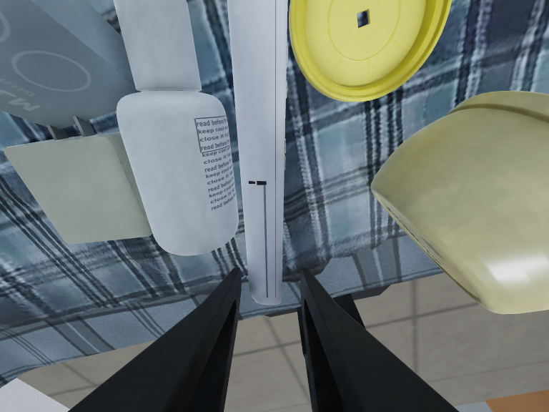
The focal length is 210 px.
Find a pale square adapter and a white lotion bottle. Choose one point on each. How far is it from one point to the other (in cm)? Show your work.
Pale square adapter: at (83, 189), depth ≈ 9.2 cm
White lotion bottle: at (196, 205), depth ≈ 7.9 cm
Offset across the image ≈ 5.6 cm
Depth offset = 9.2 − 7.9 = 1.3 cm
Straight-line distance = √(offset across the image² + depth offset²) = √(5.6² + 1.3²) = 5.7 cm
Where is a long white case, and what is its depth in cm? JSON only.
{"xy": [249, 42], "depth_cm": 5.5}
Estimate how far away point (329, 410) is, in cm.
7.3
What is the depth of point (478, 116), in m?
0.065
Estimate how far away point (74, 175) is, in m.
0.089
